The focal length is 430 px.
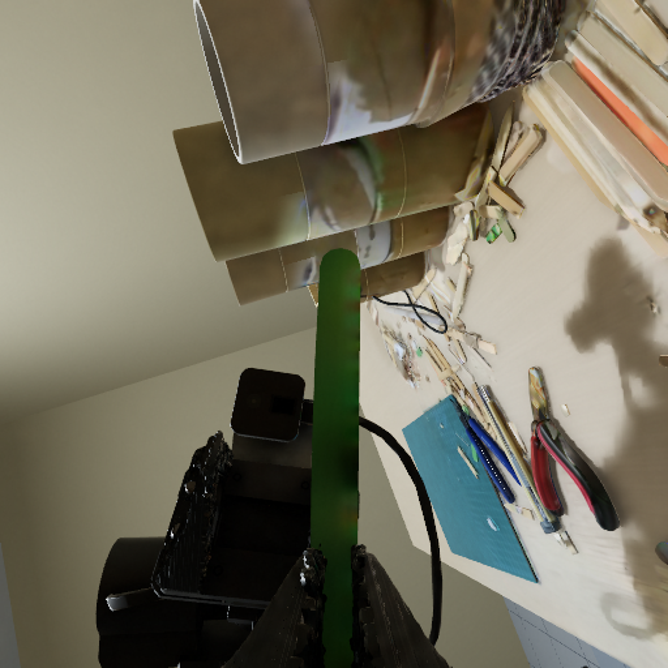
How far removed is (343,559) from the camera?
0.09m

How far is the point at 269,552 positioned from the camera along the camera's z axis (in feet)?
0.72

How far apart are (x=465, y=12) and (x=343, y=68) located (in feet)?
0.22

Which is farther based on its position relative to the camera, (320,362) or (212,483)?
(212,483)

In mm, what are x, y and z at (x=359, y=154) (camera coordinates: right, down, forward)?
(17, -122, 292)

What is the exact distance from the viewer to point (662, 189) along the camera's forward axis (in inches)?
8.06

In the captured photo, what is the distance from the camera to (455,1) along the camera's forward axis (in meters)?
0.21

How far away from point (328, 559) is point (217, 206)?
0.24 metres

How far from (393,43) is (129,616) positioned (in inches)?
13.83

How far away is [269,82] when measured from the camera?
7.90 inches

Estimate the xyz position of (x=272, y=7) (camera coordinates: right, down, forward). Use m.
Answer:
(-0.028, -0.148, 0.194)

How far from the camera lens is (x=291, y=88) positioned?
8.06 inches

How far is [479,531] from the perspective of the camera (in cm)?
57.7

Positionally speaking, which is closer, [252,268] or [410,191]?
[410,191]

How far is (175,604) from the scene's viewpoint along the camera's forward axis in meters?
0.26

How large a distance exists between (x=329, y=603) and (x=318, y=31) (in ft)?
0.74

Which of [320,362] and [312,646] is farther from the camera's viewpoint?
[320,362]
